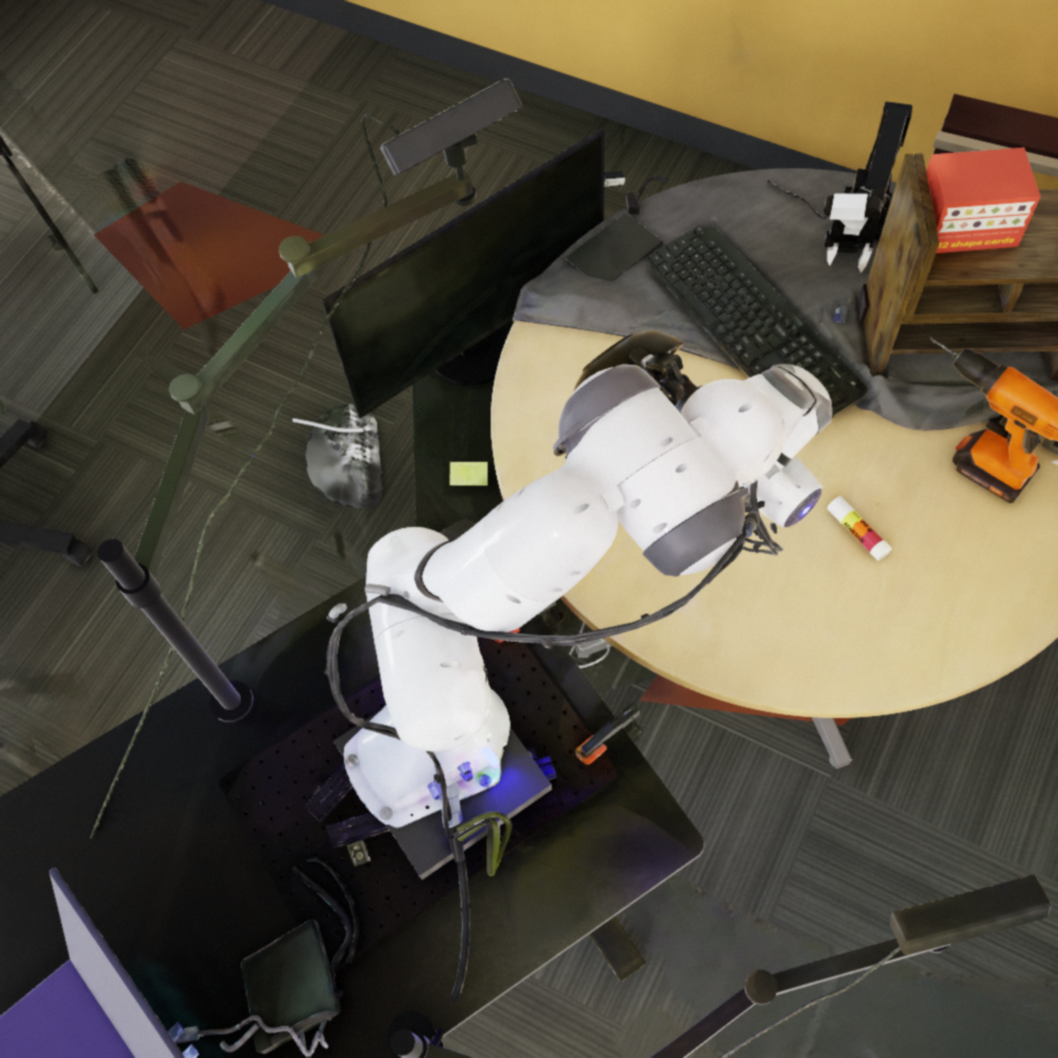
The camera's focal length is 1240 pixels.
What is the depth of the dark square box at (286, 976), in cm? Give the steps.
Real size ≈ 10.5 cm
Edges: (245, 987), (329, 966)
Size in pixels = √((329 - 245)² + (987 - 966)²) = 87 px
Distance from the camera = focal length × real size / size in pixels = 1240 × 10.5 / 87 = 149.7 cm
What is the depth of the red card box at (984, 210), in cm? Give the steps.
Real size ≈ 14.2 cm
Edges: (980, 150), (988, 248)
Size in pixels = √((988 - 980)² + (248 - 150)²) = 98 px
Distance from the camera = focal length × real size / size in pixels = 1240 × 14.2 / 98 = 179.7 cm
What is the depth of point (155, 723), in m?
1.74
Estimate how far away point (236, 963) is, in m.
1.58
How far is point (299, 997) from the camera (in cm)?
152.6
